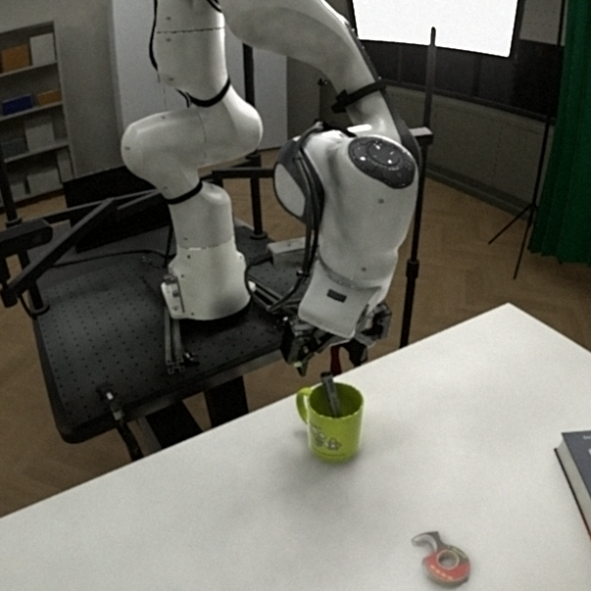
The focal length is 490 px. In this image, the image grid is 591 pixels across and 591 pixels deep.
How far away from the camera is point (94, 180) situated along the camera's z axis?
1.318 meters

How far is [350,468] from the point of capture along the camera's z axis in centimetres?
70.6

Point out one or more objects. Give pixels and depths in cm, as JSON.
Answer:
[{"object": "green mug", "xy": [341, 440], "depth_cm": 69.3}]

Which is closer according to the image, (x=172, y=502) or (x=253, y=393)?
(x=172, y=502)

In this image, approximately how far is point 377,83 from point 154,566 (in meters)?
0.675

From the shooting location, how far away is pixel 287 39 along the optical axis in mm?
529

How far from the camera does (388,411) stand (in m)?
0.816

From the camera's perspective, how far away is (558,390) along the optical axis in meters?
0.838

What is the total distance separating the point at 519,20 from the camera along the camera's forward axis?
0.889 m

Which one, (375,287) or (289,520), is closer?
(375,287)

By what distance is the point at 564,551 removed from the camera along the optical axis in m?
0.538

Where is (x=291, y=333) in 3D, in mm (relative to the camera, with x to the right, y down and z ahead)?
(-5, 47, 604)

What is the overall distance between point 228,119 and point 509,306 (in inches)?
30.60

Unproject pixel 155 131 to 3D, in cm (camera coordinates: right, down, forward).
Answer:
(-22.7, -26.8, 74.9)

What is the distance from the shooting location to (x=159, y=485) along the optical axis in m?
0.689

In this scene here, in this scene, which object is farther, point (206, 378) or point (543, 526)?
point (206, 378)

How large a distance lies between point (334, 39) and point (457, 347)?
66.9 cm

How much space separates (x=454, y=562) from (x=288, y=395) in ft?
4.607
